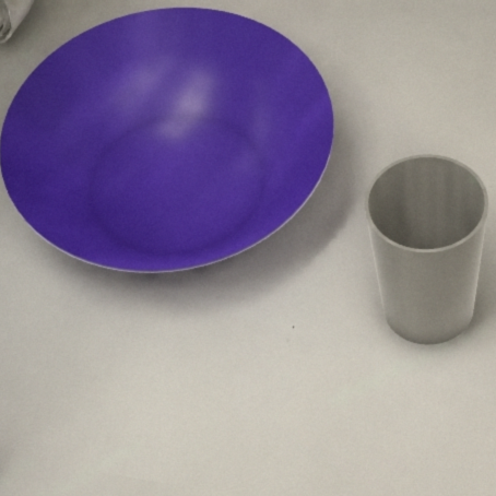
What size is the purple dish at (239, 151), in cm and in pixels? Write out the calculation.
Real size ≈ 20.1 cm
Edges: (1, 173), (331, 107)
Size in the image = √((331 - 1)² + (173 - 107)²) = 337 px
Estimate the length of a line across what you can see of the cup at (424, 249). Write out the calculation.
Real size ≈ 5.9 cm
Edges: (372, 249), (481, 249)
Size in the image = 481 - 372 = 109 px
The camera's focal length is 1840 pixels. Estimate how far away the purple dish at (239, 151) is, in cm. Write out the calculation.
Distance from the camera = focal length × real size / size in the image = 1840 × 20.1 / 337 = 109.7 cm
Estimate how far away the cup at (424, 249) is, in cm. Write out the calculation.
Distance from the camera = focal length × real size / size in the image = 1840 × 5.9 / 109 = 99.6 cm
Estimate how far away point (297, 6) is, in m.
1.22
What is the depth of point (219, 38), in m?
1.15
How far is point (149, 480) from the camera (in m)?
1.02
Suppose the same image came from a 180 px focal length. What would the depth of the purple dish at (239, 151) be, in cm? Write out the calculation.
Distance from the camera = focal length × real size / size in the image = 180 × 20.1 / 337 = 10.7 cm
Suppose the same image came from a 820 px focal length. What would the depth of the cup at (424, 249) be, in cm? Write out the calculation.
Distance from the camera = focal length × real size / size in the image = 820 × 5.9 / 109 = 44.4 cm
